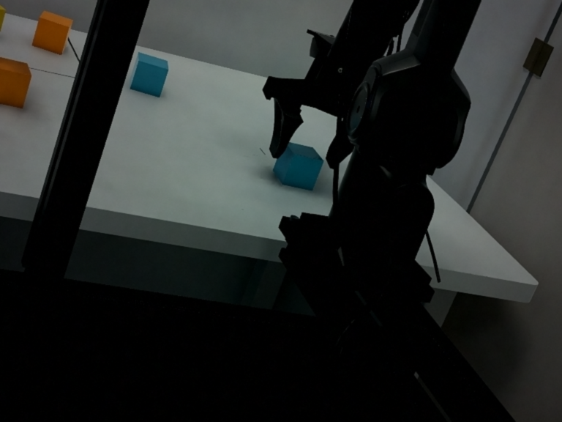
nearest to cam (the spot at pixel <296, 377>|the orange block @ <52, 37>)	The spot at pixel <296, 377>.
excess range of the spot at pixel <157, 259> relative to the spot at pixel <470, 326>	0.4 meters.
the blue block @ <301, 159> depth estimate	1.3 meters.
